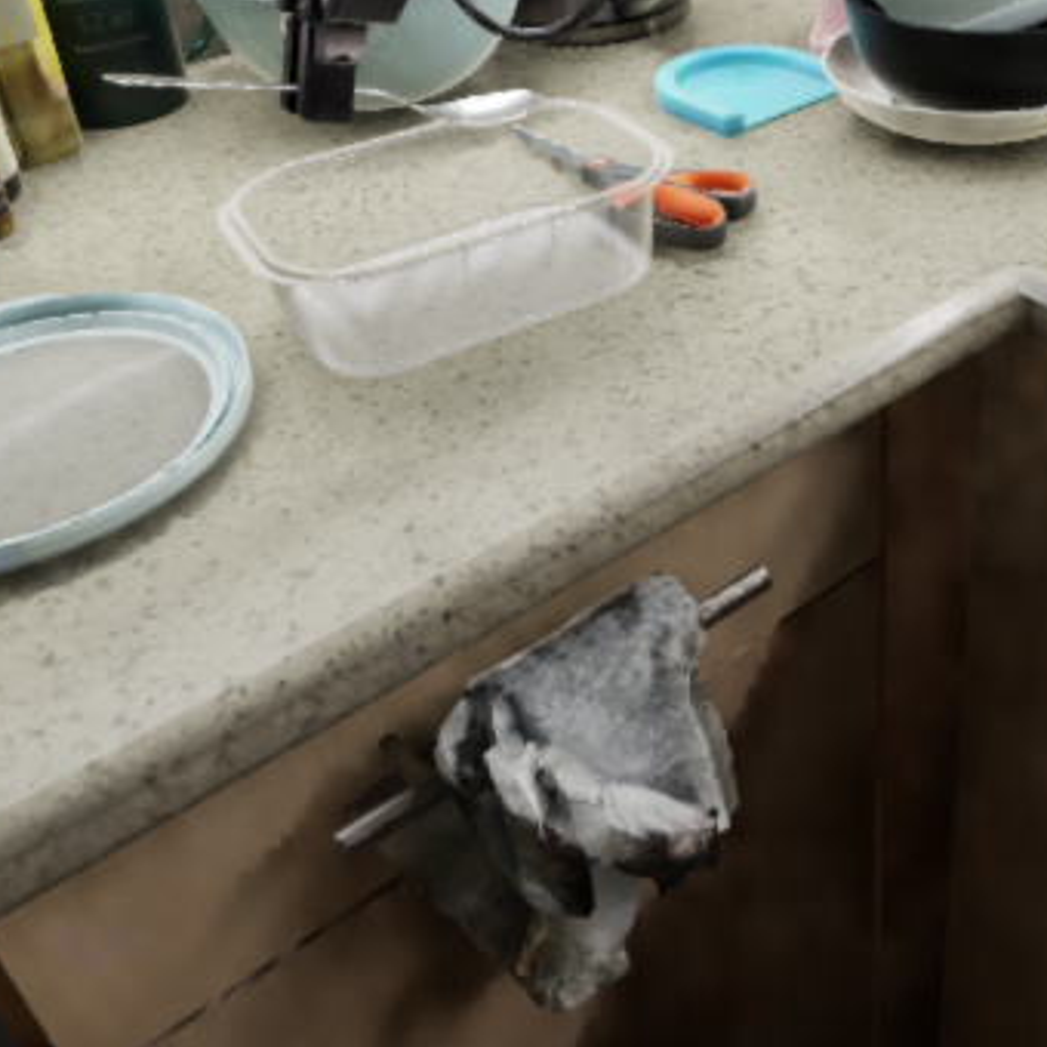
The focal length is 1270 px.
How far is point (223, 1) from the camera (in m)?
0.73
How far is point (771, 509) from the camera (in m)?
0.60
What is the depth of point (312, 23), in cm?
48.5
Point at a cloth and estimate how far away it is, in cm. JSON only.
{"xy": [605, 685], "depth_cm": 49.6}
